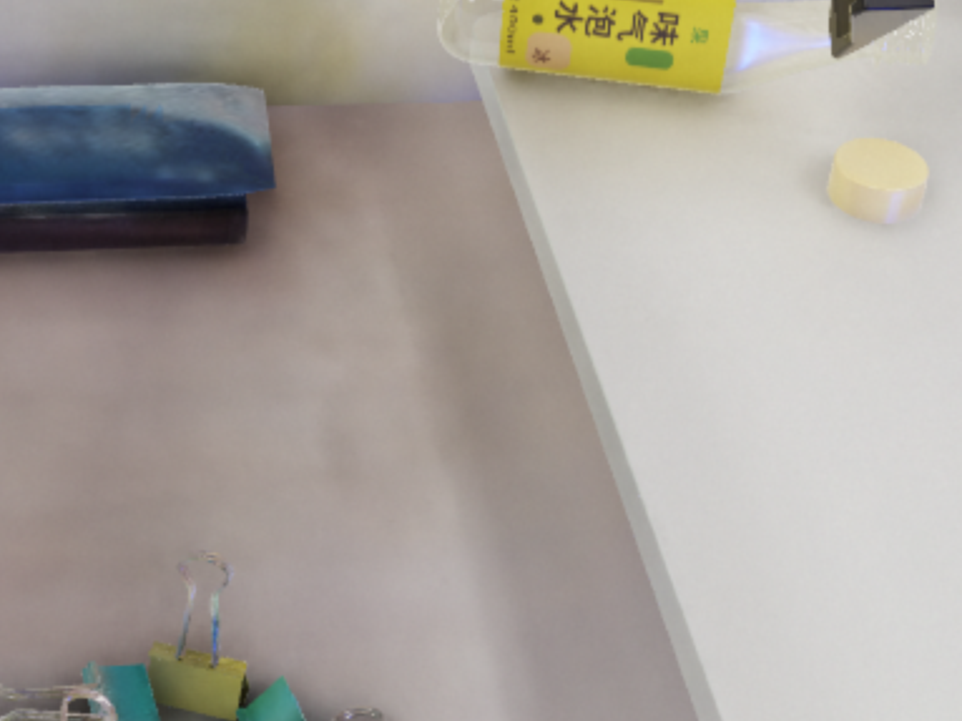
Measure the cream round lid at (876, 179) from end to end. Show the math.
True size: about 3.1 cm
Endpoints: (831, 168), (924, 192)
Size in pixels = sqrt((924 - 831)^2 + (192 - 168)^2) = 96 px
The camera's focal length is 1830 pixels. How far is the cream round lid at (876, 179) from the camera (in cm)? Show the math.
Distance = focal length * true size / size in pixels = 1830 * 3.1 / 96 = 59.1 cm
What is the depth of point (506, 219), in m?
0.68
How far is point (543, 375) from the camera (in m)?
0.61
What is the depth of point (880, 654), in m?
0.45
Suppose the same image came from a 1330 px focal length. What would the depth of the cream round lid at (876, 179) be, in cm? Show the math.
Distance = focal length * true size / size in pixels = 1330 * 3.1 / 96 = 42.9 cm
